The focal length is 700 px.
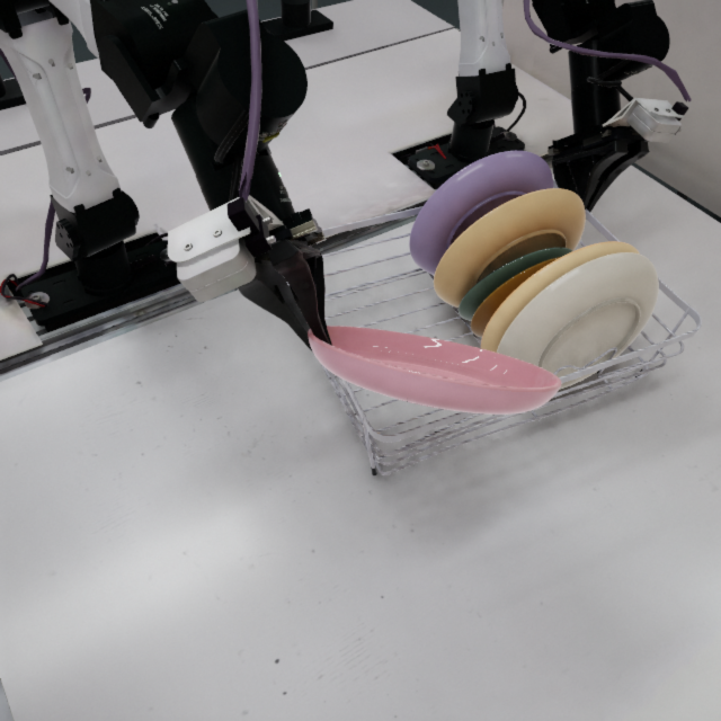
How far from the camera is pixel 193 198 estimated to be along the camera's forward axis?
1045mm

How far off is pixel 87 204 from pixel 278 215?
1.231 ft

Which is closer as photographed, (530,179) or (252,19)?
(252,19)

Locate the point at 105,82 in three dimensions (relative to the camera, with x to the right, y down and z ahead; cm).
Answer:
(-46.5, -50.6, 126.7)

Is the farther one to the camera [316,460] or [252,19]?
[316,460]

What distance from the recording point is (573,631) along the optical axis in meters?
0.643

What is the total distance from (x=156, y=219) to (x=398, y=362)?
0.559 meters

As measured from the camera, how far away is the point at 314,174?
1102 millimetres

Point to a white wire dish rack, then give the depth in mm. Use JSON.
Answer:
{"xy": [453, 418], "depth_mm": 655}

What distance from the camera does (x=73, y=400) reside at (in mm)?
791

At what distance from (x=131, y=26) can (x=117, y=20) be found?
0.010 m

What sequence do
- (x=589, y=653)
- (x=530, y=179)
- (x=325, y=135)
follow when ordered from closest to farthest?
(x=589, y=653)
(x=530, y=179)
(x=325, y=135)

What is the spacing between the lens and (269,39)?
1.410 ft

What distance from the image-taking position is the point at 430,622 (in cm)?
64.2

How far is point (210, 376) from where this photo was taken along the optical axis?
823 millimetres

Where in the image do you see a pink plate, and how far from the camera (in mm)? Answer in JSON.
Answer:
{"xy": [459, 375], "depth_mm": 592}

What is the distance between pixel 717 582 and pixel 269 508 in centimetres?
44.8

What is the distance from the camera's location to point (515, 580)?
0.673 m

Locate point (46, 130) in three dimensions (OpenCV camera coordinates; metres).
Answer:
(-0.318, -0.233, 0.704)
